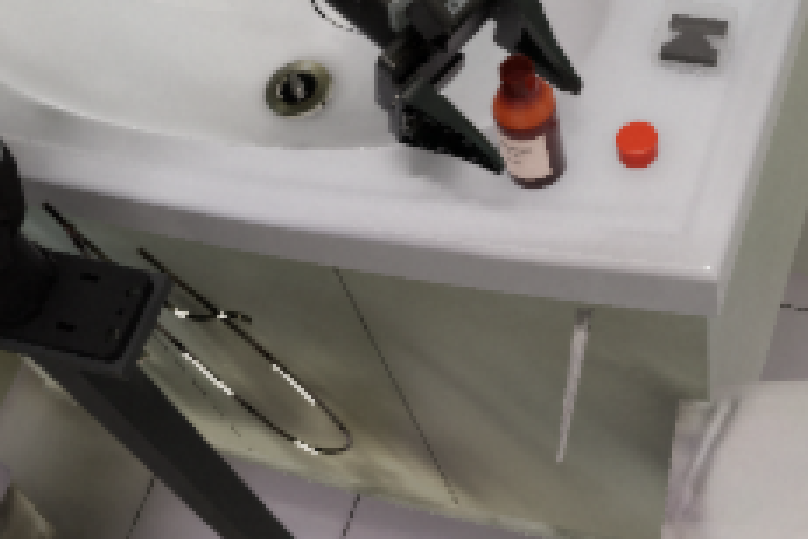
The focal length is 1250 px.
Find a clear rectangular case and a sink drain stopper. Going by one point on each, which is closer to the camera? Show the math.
Clear rectangular case: pixel (708, 26), depth ≈ 86.3 cm
Sink drain stopper: pixel (295, 78), depth ≈ 111.7 cm
Compare the depths: 86.3 < 111.7
Answer: clear rectangular case
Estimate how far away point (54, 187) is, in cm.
95.4
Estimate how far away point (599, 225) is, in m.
0.84
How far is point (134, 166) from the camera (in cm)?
93.1
